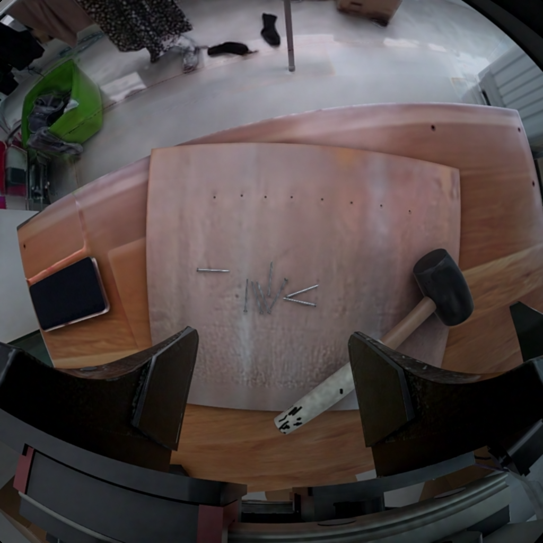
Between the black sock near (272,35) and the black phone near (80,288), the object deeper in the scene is the black sock.
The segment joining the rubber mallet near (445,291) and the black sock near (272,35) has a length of one hundred thirty centimetres.
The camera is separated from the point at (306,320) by twenty-nine centimetres.
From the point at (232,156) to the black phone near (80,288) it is twenty-seven centimetres.
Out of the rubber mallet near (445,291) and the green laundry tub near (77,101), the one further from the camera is the green laundry tub.
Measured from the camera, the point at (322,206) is twenty-eight centimetres away.
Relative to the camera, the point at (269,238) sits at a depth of twenty-eight centimetres.
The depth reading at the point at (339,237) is twenty-eight centimetres.
